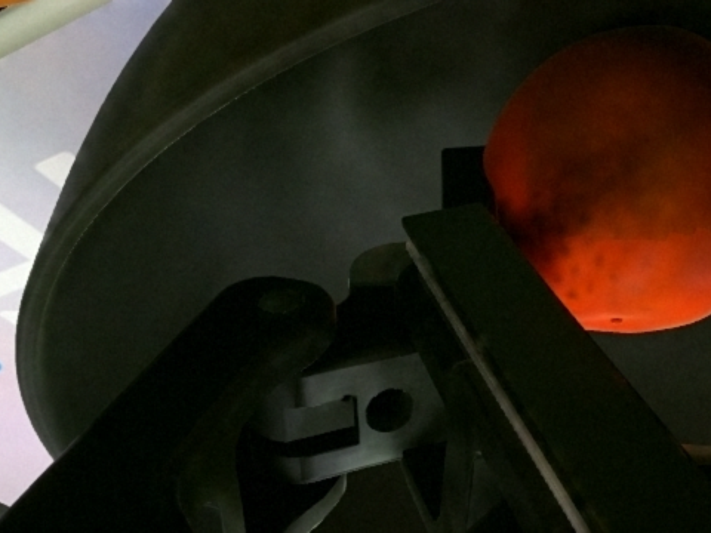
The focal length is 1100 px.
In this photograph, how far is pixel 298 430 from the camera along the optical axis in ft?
0.40

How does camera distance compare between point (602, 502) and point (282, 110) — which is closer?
point (602, 502)

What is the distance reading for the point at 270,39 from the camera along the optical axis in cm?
8.9

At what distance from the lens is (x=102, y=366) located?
161mm

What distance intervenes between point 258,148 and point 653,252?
0.07 meters

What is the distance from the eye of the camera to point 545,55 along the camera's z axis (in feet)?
0.56

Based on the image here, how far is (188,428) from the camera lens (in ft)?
0.33

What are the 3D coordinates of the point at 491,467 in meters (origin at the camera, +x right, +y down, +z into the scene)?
(0.012, 0.018, 0.098)

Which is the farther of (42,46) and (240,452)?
(42,46)

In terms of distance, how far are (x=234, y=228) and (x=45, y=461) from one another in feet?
0.49

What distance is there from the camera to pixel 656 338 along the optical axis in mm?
221

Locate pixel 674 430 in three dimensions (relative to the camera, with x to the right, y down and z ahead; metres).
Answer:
(0.065, 0.033, 0.221)

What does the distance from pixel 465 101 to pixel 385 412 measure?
0.229 feet

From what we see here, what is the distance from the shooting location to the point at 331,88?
176mm

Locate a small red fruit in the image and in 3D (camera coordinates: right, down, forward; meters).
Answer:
[693,208], at (0.042, -0.007, 0.136)

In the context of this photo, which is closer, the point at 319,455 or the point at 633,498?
the point at 633,498

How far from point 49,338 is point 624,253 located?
0.07 metres

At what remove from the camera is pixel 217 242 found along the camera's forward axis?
0.18m
